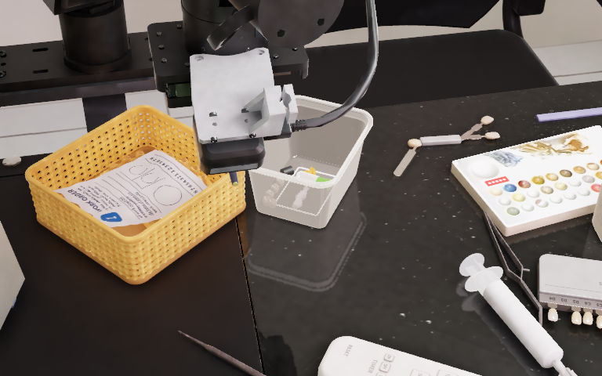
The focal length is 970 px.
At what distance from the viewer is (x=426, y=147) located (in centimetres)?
87.0

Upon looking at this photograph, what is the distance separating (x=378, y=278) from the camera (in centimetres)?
74.0

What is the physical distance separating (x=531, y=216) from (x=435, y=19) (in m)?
0.835

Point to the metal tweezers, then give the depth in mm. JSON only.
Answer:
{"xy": [513, 276], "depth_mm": 736}

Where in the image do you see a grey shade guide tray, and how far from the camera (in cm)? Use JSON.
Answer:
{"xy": [571, 283], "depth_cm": 72.4}

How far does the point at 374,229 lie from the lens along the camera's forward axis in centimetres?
78.3

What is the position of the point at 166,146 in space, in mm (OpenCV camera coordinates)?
(-117, -36, 842)

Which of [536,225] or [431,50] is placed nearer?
[536,225]

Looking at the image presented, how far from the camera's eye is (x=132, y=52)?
95.1 centimetres

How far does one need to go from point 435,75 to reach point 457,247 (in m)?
0.691

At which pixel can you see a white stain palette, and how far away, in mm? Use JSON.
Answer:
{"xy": [539, 183], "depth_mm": 818}

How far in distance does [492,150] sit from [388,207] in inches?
5.01

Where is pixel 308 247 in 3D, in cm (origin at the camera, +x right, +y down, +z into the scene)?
(0.6, 4.7, 76.6)

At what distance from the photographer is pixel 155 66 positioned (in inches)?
24.95

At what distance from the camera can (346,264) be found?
752mm

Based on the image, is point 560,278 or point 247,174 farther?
point 247,174

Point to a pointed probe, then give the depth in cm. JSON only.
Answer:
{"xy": [214, 352], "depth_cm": 67.7}

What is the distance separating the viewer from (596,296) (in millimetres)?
715

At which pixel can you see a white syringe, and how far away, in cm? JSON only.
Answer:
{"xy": [490, 279], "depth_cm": 71.3}

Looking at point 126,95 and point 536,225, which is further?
point 126,95

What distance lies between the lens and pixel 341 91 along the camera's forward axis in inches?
54.60

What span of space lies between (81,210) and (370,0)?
0.264 metres

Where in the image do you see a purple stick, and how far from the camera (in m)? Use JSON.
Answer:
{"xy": [569, 115], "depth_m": 0.906}
